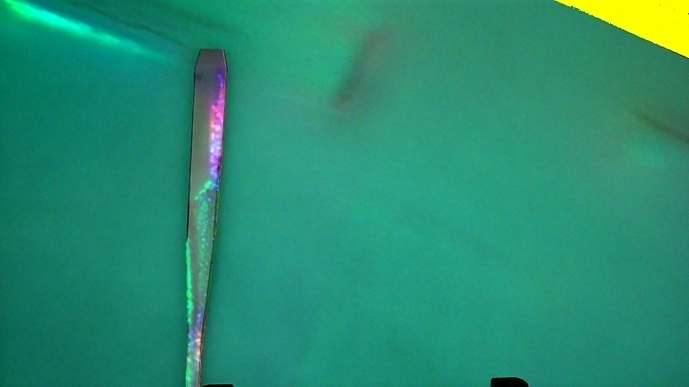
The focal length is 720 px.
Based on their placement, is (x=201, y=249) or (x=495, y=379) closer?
(x=495, y=379)

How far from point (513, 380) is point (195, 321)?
139 millimetres

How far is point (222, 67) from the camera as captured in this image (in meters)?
0.28

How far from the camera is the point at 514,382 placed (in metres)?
0.16

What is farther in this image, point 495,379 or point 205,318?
point 205,318

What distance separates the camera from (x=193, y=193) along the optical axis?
271 millimetres

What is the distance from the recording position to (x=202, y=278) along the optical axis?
265 millimetres

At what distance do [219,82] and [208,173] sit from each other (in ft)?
0.12

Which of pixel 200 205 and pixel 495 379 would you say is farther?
pixel 200 205

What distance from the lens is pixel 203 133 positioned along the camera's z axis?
0.28 meters

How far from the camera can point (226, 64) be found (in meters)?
0.28

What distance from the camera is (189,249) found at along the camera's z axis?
267 millimetres

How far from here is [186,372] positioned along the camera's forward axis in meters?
0.26

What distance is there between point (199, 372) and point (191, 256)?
4.2 cm

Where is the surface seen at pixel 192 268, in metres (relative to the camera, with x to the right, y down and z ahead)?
(-0.056, 0.028, 0.266)

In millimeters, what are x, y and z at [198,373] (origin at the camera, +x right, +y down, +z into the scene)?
(-53, 65, 259)
